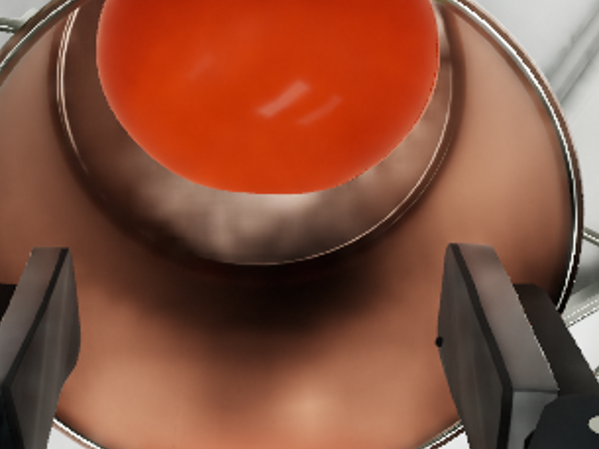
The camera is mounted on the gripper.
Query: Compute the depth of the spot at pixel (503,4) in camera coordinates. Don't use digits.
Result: seven inches
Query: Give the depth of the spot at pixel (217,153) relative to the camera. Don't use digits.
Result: five inches
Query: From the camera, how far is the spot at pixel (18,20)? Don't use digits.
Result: five inches
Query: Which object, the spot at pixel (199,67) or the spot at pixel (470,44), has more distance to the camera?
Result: the spot at pixel (470,44)
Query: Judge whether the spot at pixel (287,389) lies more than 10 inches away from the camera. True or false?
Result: false
